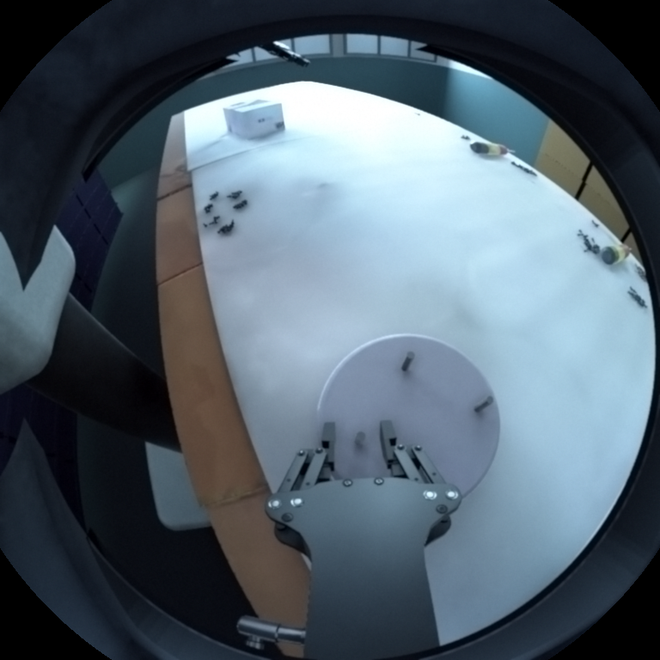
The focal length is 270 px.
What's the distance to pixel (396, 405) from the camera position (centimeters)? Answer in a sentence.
Pixel (396, 405) appears at a camera distance of 19.7 centimeters.
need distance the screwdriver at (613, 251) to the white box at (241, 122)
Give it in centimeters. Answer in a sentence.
The screwdriver at (613, 251) and the white box at (241, 122) sit about 103.2 centimeters from each other.
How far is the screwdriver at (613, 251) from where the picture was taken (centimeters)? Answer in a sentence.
The photo places the screwdriver at (613, 251) at a depth of 32.8 centimeters.
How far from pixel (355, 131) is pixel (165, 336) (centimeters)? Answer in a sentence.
As the crow flies, pixel (165, 336) to pixel (355, 131) is 76.6 centimeters.
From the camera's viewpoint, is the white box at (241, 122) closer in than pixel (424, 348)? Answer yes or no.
no
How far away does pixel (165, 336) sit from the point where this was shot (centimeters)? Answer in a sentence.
Relative to the camera, pixel (165, 336) sits at a depth of 30.6 centimeters.
